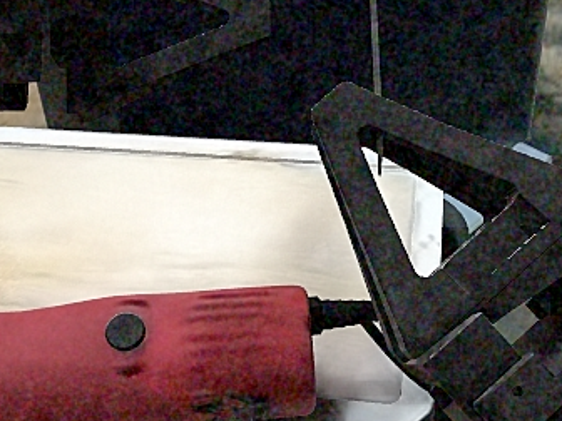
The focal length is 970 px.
Input: Estimate the camera's range to the point at (519, 299). Answer in a sentence.
Output: Looking through the camera, the point at (519, 299) is about 25.3 cm away.
Input: Estimate the camera's range to the point at (204, 74). Answer in a sentence.
Output: Looking through the camera, the point at (204, 74) is about 107.5 cm away.
Input: Estimate the camera's range to the point at (72, 341). Answer in a sentence.
Output: Looking through the camera, the point at (72, 341) is about 41.7 cm away.
Input: Estimate the camera's range to the point at (475, 264). Answer in a sentence.
Output: Looking through the camera, the point at (475, 264) is about 26.2 cm away.
Input: Estimate the camera's range to the point at (360, 35). Answer in a sentence.
Output: Looking through the camera, the point at (360, 35) is about 123.1 cm away.
Input: Estimate the camera's range to the point at (149, 263). Answer in a sentence.
Output: Looking through the camera, the point at (149, 263) is about 53.6 cm away.
Input: How far off is the point at (536, 289) from whoever took this picture? Answer in a sentence.
Output: In this image, the depth of the point at (536, 289) is roughly 25.3 cm.
Input: What's the 3D distance the point at (149, 263) to the point at (519, 299)? Answer in a sentence.
Output: distance from the point at (149, 263) to the point at (519, 299) is roughly 31.4 cm
